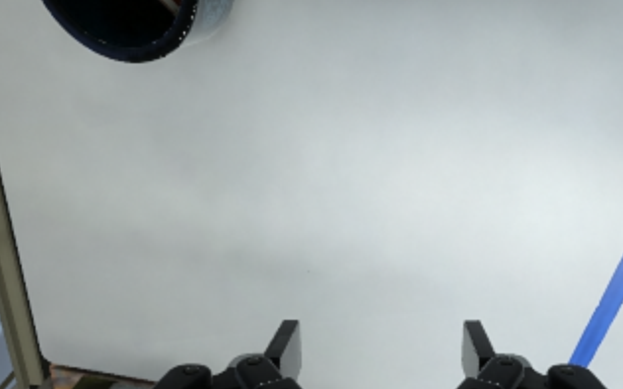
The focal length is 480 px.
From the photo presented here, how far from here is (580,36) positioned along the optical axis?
37.5cm

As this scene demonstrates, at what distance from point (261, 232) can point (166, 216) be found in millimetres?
94

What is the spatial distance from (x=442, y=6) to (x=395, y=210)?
174 millimetres

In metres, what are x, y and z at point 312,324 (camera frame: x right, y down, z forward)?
(0.004, 0.145, 0.526)

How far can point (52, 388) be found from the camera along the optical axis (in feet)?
2.061

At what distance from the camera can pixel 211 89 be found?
0.453 meters

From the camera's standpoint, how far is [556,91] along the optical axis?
0.392m

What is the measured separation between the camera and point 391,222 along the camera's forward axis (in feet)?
1.519

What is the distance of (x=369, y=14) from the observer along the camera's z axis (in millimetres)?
404

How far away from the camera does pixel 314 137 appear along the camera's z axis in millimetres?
449

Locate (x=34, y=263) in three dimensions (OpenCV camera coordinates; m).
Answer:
(-0.287, 0.079, 0.562)

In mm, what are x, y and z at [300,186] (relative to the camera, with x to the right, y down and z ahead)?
(-6, -5, 469)

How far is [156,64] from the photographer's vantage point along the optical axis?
45.4 centimetres

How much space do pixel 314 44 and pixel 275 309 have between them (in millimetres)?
270

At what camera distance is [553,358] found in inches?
19.01

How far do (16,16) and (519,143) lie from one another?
0.430 meters

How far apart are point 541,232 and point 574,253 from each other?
43mm

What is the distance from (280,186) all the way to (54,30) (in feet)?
0.716
